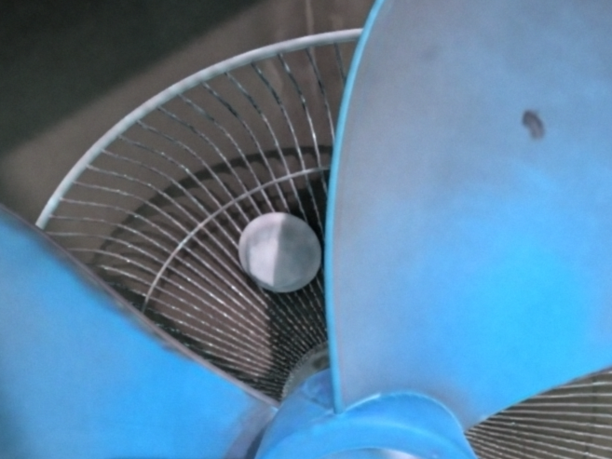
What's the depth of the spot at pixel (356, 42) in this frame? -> 17.8 cm
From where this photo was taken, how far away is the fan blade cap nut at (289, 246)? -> 16.3 cm
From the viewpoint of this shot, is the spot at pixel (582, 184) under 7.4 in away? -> yes
